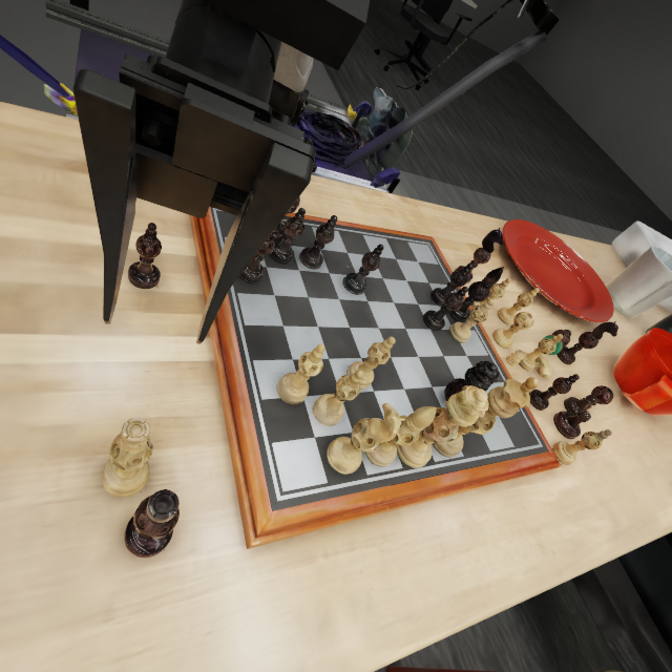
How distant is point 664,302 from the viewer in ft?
3.20

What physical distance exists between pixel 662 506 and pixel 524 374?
0.779 ft

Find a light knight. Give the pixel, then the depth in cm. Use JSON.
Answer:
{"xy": [347, 447], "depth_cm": 35.5}

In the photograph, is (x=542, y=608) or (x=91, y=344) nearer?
(x=91, y=344)

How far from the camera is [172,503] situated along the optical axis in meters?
0.24

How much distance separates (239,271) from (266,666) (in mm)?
254

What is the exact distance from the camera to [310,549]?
13.12 inches

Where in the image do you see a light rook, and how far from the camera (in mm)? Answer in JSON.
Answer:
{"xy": [128, 444], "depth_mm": 254}

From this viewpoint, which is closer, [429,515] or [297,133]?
[297,133]

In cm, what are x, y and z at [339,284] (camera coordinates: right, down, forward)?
(0.4, -6.1, 50.4)

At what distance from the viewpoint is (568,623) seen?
5.109 ft

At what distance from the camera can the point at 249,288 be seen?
437 mm

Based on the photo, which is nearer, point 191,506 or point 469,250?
point 191,506

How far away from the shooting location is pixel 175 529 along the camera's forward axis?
30.1 cm

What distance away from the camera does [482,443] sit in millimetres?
454

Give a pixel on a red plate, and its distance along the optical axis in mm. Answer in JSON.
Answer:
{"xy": [552, 272], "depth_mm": 827}

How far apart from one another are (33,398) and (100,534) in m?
0.11

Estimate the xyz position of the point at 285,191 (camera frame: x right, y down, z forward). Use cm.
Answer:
(-2.4, -6.8, 20.3)

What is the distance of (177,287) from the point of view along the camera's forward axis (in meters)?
0.42

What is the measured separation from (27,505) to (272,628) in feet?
0.59

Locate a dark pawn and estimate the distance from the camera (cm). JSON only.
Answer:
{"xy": [437, 294], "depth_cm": 56.3}
